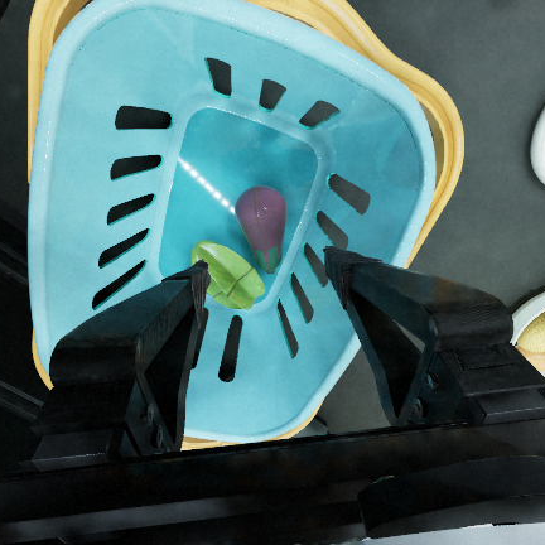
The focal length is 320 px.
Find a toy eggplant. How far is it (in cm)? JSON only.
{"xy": [257, 218], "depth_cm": 23.9}
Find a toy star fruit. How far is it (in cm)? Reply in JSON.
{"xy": [240, 290], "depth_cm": 27.6}
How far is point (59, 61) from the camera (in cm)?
12.4
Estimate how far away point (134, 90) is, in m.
0.175
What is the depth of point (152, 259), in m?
0.299
